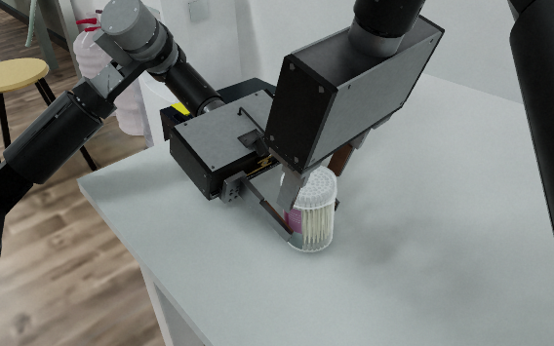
From the lens, the stool at (x=34, y=70) is about 68.2 in away.
When the surface at (x=524, y=60) and the surface at (x=168, y=38) are compared by distance to the camera, the closer is the surface at (x=524, y=60).
The Euclidean distance from the stool at (x=34, y=70) to the surface at (x=398, y=320) measures 70.2 in.
The estimated distance from the surface at (x=168, y=38) to the surface at (x=465, y=285) is 17.0 in.
The range from the camera to the surface at (x=354, y=195) is 21.9 in.
